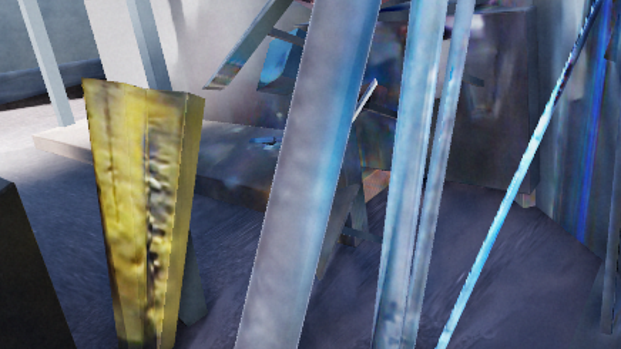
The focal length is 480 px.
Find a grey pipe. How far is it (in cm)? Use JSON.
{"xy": [308, 116], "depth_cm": 34.7}
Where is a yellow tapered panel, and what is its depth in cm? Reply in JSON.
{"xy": [168, 284], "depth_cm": 53.5}
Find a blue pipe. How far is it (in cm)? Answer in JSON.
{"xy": [422, 64], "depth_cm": 37.5}
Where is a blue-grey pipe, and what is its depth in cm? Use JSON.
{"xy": [437, 165], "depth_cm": 43.1}
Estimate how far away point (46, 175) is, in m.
1.187
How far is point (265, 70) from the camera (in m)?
0.813
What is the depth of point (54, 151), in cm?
134.6
